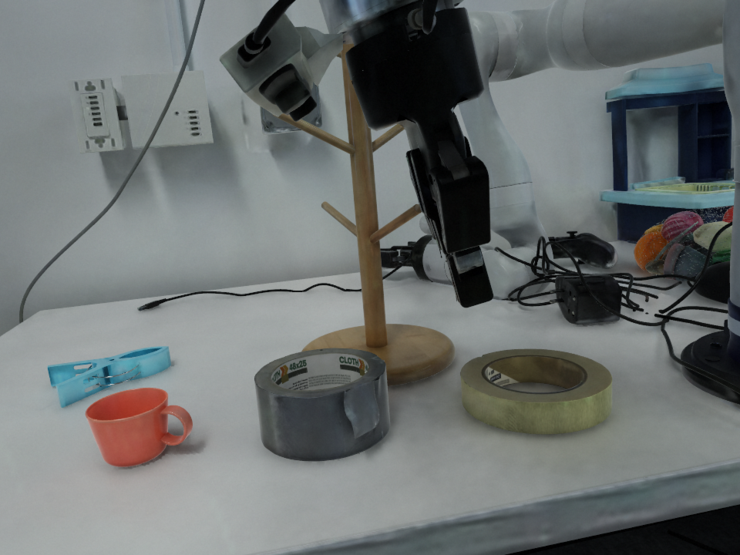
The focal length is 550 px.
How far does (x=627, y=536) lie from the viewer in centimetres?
136.0

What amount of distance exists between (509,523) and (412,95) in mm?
252

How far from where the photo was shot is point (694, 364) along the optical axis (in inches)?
18.80

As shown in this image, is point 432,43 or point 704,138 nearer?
point 432,43

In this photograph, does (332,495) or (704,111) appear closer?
(332,495)

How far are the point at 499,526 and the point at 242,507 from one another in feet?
0.513

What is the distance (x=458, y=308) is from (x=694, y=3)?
418 mm

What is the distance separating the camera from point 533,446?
1.275ft

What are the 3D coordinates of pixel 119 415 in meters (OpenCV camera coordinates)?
(-0.198, 0.109, 0.431)

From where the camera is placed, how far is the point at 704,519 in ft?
4.601

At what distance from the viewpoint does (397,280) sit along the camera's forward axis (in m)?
0.968

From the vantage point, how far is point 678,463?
0.356 meters

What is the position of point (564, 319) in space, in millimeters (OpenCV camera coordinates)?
(233, 50, 670)

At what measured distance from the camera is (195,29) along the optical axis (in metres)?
0.770

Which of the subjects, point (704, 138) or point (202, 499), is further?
point (704, 138)

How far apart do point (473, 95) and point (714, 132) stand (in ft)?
3.564

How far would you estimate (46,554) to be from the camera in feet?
1.017
